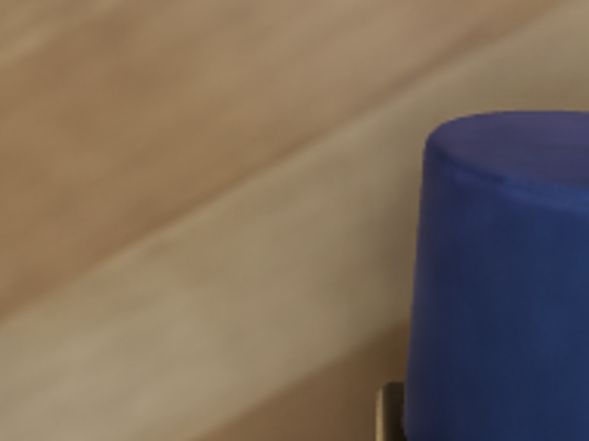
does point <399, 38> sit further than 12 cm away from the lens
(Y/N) Y
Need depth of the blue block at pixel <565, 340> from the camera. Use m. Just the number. 0.129
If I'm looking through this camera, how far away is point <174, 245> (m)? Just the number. 0.175
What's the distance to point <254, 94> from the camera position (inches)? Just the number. 6.6
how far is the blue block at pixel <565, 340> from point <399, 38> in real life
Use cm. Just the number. 5.1
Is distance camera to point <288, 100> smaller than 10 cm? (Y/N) N
